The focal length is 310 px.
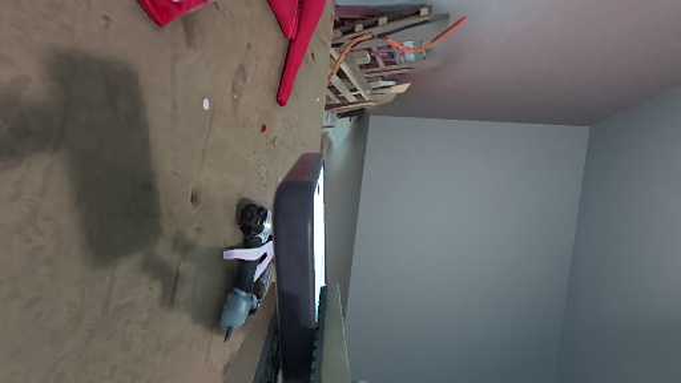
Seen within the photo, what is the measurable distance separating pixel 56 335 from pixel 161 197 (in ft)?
0.510

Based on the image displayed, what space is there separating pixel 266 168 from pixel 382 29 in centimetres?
143.1

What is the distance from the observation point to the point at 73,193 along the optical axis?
0.277m

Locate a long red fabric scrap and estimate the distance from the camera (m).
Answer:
[311,11], 0.639 m

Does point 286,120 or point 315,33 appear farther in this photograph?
point 315,33

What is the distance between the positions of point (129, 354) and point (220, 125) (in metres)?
0.298

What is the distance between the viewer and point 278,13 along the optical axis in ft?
1.755

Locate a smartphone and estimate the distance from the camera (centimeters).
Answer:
[291,282], 9.6 centimeters

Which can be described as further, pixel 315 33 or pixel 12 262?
pixel 315 33

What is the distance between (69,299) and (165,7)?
0.999ft

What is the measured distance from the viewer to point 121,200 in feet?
1.050

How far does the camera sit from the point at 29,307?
0.256 metres

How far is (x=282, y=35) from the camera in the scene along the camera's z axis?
22.64 inches

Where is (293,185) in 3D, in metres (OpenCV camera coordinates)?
(-0.014, -0.002, 0.096)

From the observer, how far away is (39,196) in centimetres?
25.3

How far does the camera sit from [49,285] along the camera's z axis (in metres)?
0.268

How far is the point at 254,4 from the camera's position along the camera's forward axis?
1.597 feet

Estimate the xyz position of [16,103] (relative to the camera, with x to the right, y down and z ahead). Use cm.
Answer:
(-24.0, -6.6, 23.3)

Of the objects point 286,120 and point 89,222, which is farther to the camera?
point 286,120
